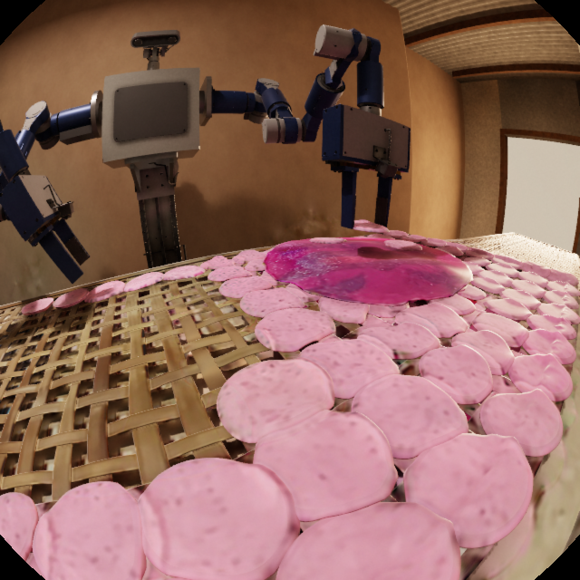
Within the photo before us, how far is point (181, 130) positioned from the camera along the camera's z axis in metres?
0.583

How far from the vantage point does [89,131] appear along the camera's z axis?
493 millimetres

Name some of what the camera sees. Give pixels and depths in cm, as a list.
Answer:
- disc (496, 493): 7.3 cm
- woven tray (101, 468): 11.0 cm

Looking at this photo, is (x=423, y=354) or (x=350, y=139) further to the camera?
(x=350, y=139)

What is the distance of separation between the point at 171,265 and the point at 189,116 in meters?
0.445

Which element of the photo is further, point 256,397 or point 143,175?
point 143,175

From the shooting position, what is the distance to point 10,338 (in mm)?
233

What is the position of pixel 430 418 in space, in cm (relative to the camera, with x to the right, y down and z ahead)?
(9.1, 8.3, 13.8)

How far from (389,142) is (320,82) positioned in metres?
0.194

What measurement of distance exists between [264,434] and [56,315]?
16.08 inches

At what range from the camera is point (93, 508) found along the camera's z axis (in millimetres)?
77

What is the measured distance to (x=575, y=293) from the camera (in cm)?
27.7

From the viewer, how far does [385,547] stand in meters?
0.070

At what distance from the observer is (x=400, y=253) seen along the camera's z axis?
0.452 m

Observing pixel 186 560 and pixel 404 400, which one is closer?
pixel 186 560

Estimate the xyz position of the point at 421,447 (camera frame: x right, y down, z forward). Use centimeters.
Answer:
(7.6, 9.1, 11.9)

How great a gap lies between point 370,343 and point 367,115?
12.52 inches

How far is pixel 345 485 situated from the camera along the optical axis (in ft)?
0.346
